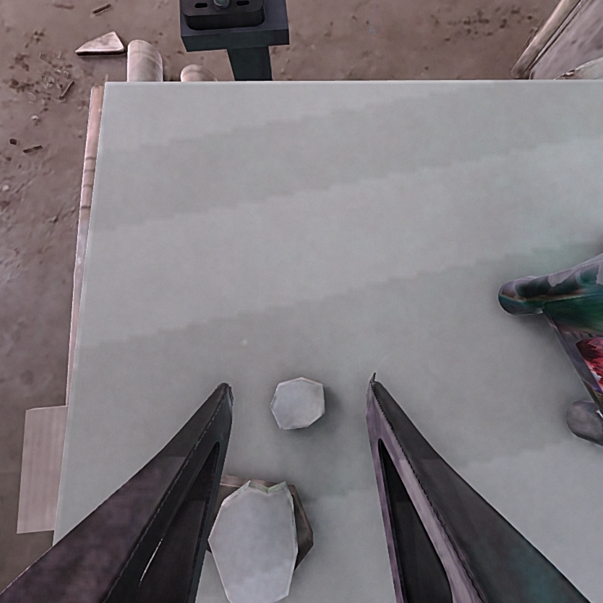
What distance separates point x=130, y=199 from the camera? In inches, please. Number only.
5.2
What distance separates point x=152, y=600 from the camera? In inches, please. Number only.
2.7
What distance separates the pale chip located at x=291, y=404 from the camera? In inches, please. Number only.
4.3
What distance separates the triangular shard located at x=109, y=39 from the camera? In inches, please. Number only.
23.5
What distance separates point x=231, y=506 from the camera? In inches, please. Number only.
3.9
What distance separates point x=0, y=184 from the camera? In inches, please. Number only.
21.8
